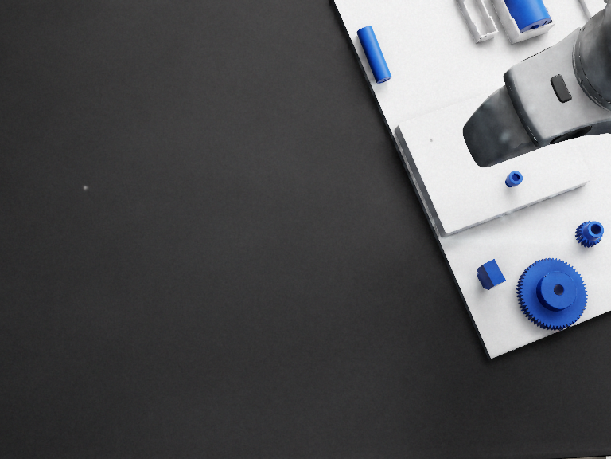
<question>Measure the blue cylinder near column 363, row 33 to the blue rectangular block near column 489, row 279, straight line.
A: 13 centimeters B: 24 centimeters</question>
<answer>B</answer>
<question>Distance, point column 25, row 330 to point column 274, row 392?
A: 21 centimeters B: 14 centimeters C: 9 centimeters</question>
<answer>A</answer>
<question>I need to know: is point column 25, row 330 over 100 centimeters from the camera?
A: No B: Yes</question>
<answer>B</answer>
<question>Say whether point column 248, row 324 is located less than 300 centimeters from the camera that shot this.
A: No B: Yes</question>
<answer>B</answer>
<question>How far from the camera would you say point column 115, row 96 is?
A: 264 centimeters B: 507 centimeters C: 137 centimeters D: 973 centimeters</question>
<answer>C</answer>
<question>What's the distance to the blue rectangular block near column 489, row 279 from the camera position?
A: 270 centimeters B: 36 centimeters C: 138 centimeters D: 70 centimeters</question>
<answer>C</answer>
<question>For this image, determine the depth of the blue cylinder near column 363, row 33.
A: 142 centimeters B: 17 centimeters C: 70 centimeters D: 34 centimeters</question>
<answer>A</answer>
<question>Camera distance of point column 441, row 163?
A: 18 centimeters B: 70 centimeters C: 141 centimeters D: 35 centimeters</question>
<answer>C</answer>
